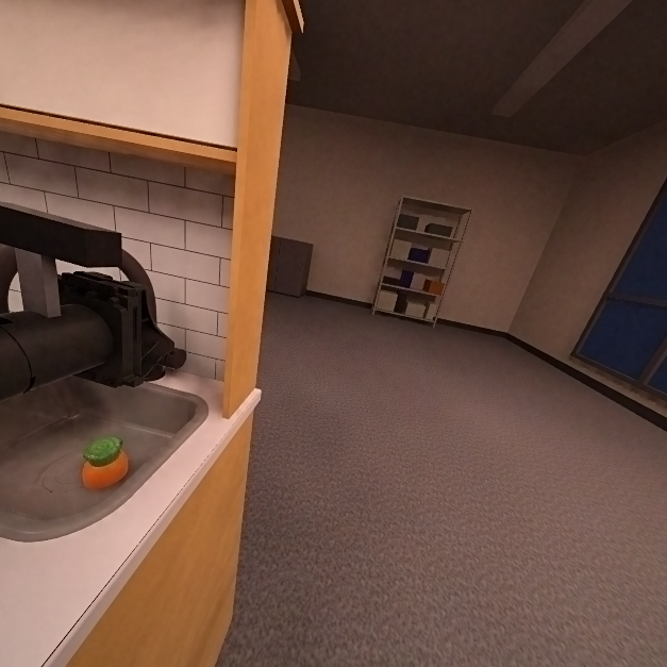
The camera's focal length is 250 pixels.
(1) What's the distance to the carrot seen at (103,467) from the camera position?
Solution: around 0.264 metres
(2) Depth to the spot at (313,382), please.
Solution: around 1.678 metres
(3) What's the distance to the spot at (190,205) from the camera position?
Solution: around 0.313 metres
(4) Ranking the spot at (605,557) and the spot at (23,95) by distance from the camera, which comes out farther?
Solution: the spot at (605,557)
(5) What distance separates the spot at (11,326) from the camera?
Solution: around 0.164 metres
